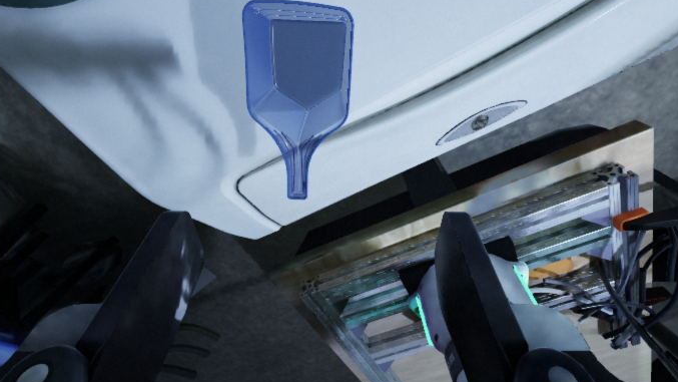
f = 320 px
Assess if the blue scoop at (286, 76) is at a larger distance from the camera than the washing machine at (343, 160). (yes/no)
No
Could you estimate how far the surface at (86, 158) is from the camera? Report lengths in metres.
Approximately 1.367 m.
What's the camera depth reading for the surface at (597, 45)? Report lengths in metres.
Approximately 0.272 m.
Find the real distance, not the image one, between the blue scoop at (286, 76) and the surface at (321, 317). Report lengths in metres.
I'd say 0.433 m.
Let me know how far beyond the surface at (136, 285) the surface at (479, 228) sits along the viewing direction. Report lengths in metres.
The gap is 0.394 m.
